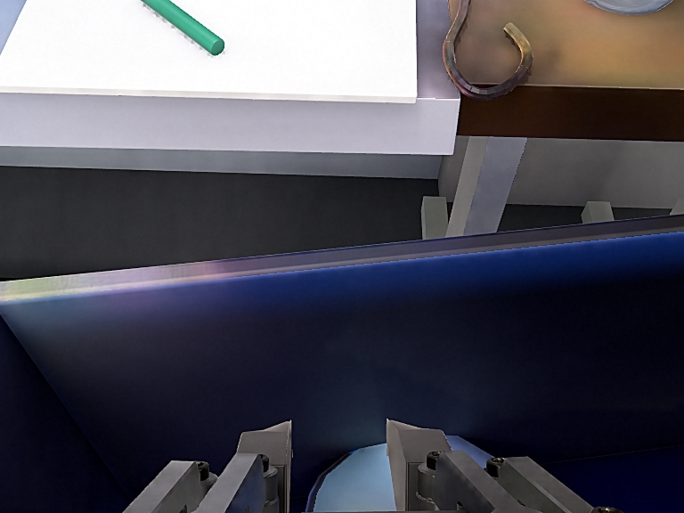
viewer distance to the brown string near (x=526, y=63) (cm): 36
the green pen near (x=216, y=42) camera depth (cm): 35
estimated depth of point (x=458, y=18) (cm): 38
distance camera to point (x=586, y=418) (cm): 58
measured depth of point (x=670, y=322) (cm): 46
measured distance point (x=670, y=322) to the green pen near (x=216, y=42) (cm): 32
